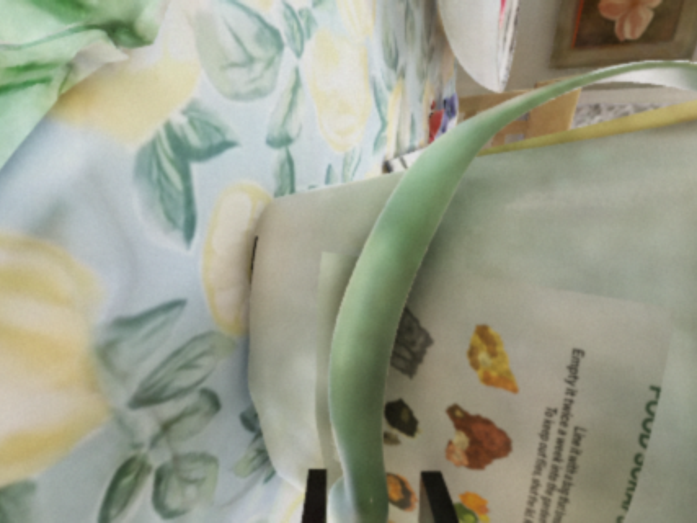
Which object lies further away from the lens, the point at <309, 64> or the point at <209, 257>? Tell me briefly. It would be the point at <309, 64>.
Which object lies further away from the lens, the point at <640, 424> or the point at <144, 231>? Tell me briefly. It would be the point at <144, 231>.
Which object lies further away from the lens, the point at <106, 154> or the point at <247, 17>? Tell me briefly. It would be the point at <247, 17>.
More than 4 cm between the camera and the point at <87, 33>? Write 1 for yes and 0 for no. 1
Compute the norm of the vector from the point at <309, 64> to the point at <209, 257>. Round it. Tell me briefly. About 13 cm apart.
